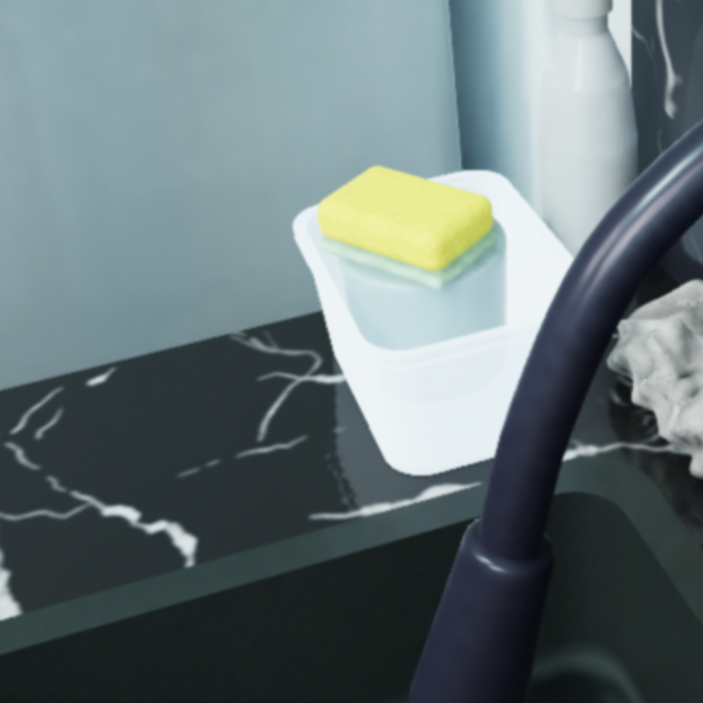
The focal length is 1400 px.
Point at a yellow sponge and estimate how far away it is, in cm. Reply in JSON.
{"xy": [441, 226], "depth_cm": 64.1}
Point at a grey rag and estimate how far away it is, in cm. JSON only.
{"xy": [687, 345], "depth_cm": 64.8}
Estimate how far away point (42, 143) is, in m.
0.854
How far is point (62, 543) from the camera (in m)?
0.630
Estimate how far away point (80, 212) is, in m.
0.883
